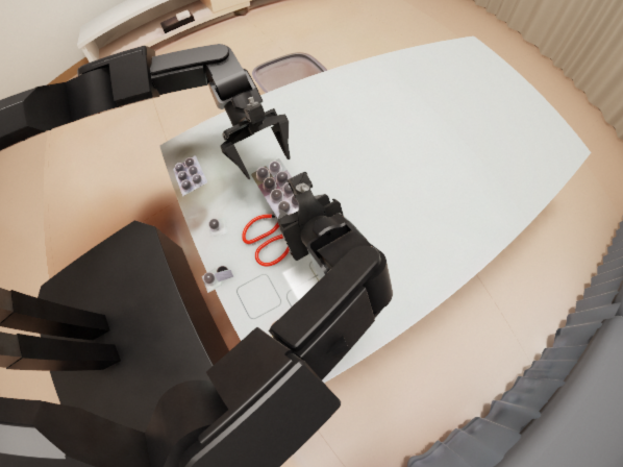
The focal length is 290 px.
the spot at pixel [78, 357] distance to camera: 0.473 metres.
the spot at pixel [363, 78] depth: 0.761 metres.
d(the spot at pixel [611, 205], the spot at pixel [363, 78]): 1.754 metres.
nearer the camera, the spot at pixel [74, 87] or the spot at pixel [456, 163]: The spot at pixel [74, 87].
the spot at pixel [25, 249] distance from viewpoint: 1.009 metres.
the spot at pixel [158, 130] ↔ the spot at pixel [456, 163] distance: 1.309 metres.
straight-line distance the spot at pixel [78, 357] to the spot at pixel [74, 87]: 0.579 metres.
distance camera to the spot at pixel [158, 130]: 1.233 metres.
